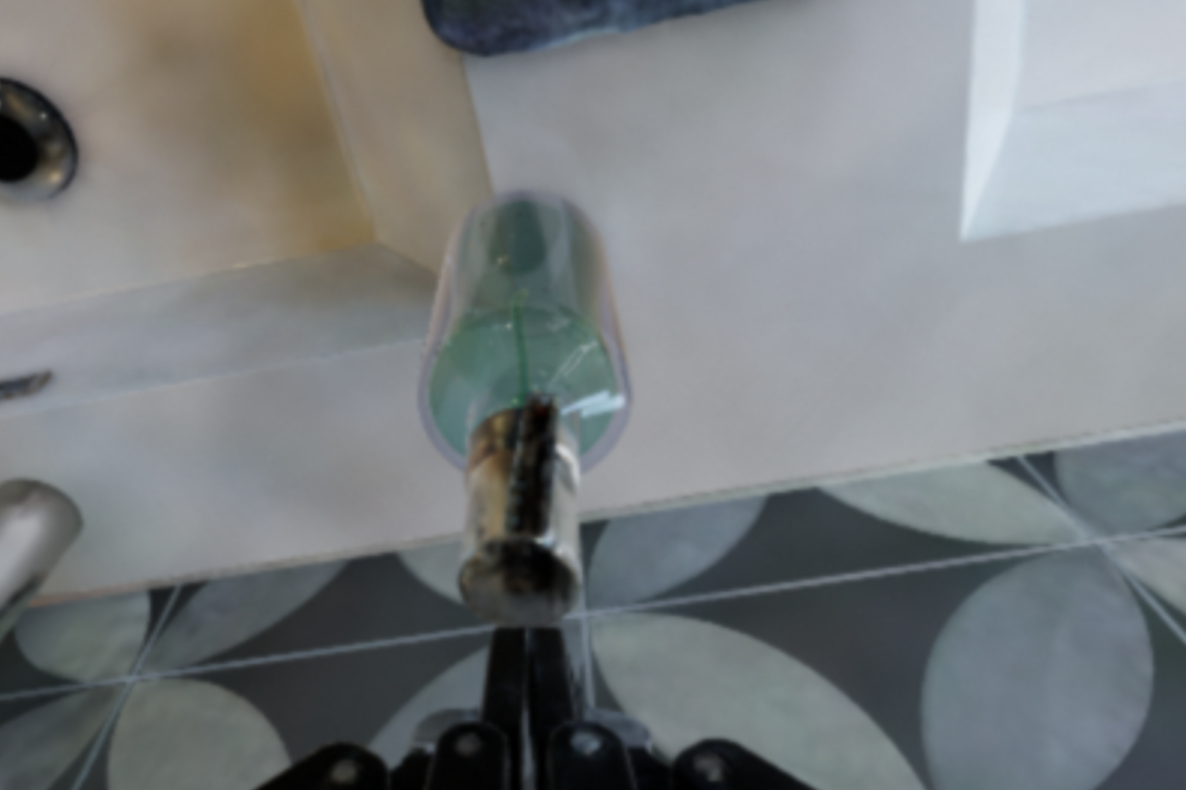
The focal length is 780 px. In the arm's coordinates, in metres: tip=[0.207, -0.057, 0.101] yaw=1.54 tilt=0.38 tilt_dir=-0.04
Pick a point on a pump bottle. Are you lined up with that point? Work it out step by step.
Pump bottle: pixel (490, 352)
Going straight down, the gripper lands at: (526, 617)
Error right in the picture: about -0.011 m
Error up in the picture: about 0.028 m
Picture right, in the arm's axes = (cos(yaw), sin(yaw)) = (cos(1.54), sin(1.54)) = (0.031, 1.000)
Picture up, in the arm's axes = (-sin(yaw), cos(yaw)) = (-1.000, 0.031)
Move = error right * picture right + error up * picture up = -0.011 * (0.031, 1.000) + 0.028 * (-1.000, 0.031) = (-0.028, -0.010) m
Goal = tip + move = (0.207, -0.057) + (-0.028, -0.010) = (0.179, -0.067) m
Length of the move = sqrt((-0.028)^2 + (-0.010)^2) = 0.030 m
Lined up (within 0.02 m)? 0.030 >= 0.02, so no
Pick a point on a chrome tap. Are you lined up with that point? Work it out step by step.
Chrome tap: pixel (4, 563)
Going straight down, the gripper lands at: (526, 617)
Error right in the picture: about -0.241 m
Error up in the picture: about -0.124 m (measured in the arm's xy plane; from this camera angle, the point appears above the landing spot)
Picture right, in the arm's axes = (cos(yaw), sin(yaw)) = (cos(1.54), sin(1.54)) = (0.031, 1.000)
Picture up, in the arm's axes = (-sin(yaw), cos(yaw)) = (-1.000, 0.031)
Move = error right * picture right + error up * picture up = -0.241 * (0.031, 1.000) + (-0.124) * (-1.000, 0.031) = (0.117, -0.245) m
Goal = tip + move = (0.207, -0.057) + (0.117, -0.245) = (0.324, -0.302) m
Length of the move = sqrt(0.117^2 + (-0.245)^2) = 0.272 m
Lined up (within 0.02 m)? 0.272 >= 0.02, so no
